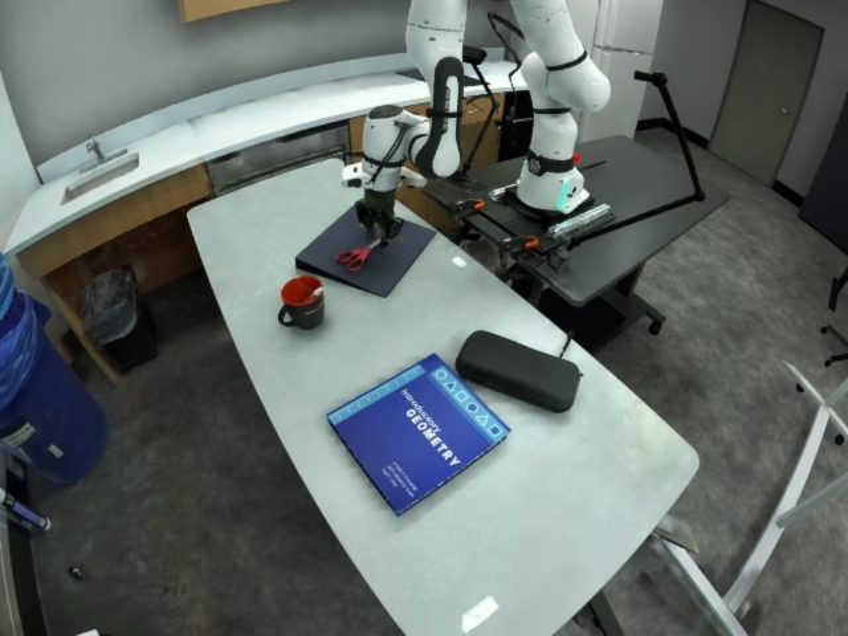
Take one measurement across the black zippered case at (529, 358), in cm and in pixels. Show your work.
Actual span ≈ 22.7 cm
Edges: (468, 336), (580, 378)
Apparent span = √((580 − 468)² + (378 − 336)²) = 120 px
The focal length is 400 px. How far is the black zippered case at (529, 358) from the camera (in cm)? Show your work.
Depth = focal length × actual span / apparent span = 400 × 22.7 / 120 = 75.7 cm
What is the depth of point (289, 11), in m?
1.568
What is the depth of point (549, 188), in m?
0.954
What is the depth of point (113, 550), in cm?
104.4
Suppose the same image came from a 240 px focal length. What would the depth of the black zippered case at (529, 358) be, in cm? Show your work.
Depth = focal length × actual span / apparent span = 240 × 22.7 / 120 = 45.4 cm
